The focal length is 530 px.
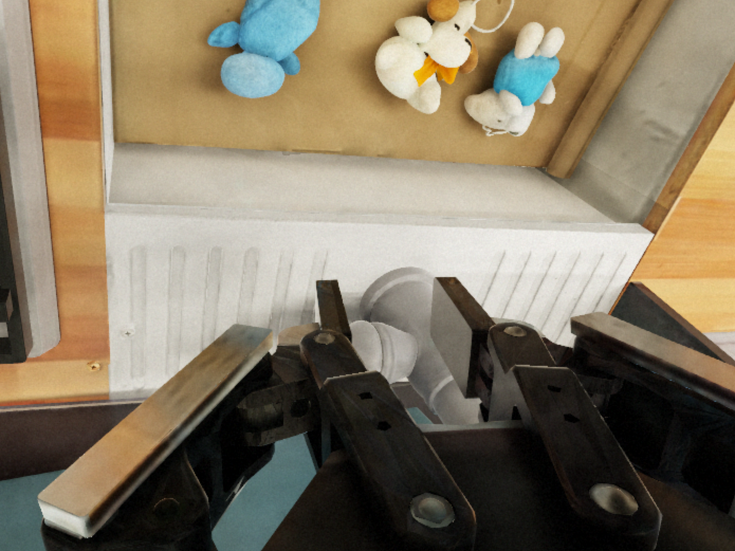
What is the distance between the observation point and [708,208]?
35.9cm

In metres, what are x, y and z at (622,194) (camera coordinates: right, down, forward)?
(0.171, -0.056, 0.381)

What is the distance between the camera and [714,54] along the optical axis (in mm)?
325

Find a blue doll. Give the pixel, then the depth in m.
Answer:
(280, 28), 0.268 m

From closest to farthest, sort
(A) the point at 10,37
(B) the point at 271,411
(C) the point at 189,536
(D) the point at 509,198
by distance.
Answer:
1. (C) the point at 189,536
2. (B) the point at 271,411
3. (A) the point at 10,37
4. (D) the point at 509,198

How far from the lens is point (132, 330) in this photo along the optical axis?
10.31 inches

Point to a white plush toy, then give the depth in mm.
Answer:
(455, 19), 302 mm

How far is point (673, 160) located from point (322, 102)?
0.719 feet

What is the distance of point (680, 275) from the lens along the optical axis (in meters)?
0.391

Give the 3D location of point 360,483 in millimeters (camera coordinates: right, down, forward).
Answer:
(-2, 34, 86)

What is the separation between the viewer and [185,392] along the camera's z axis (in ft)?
0.313

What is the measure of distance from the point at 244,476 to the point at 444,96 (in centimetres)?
30.3

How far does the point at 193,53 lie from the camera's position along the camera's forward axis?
282mm

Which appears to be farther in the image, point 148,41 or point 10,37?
point 148,41

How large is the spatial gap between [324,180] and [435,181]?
0.086 metres

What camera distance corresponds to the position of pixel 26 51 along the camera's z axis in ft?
0.576

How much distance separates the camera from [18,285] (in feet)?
0.670

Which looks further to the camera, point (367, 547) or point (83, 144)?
point (83, 144)

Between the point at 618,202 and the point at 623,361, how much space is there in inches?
11.61
